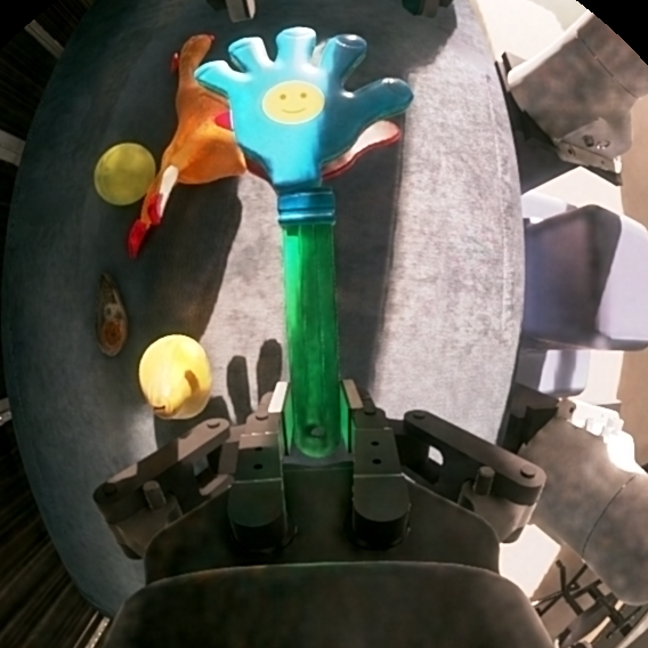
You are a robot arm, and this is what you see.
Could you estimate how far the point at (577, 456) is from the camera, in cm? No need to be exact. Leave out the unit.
22

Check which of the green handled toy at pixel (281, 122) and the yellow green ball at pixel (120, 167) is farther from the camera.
yellow green ball

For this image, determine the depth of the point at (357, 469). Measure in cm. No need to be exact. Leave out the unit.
7

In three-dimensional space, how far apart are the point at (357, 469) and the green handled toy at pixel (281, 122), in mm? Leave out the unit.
160

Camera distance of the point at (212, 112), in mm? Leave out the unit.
210

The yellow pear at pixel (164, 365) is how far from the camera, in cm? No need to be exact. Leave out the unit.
22

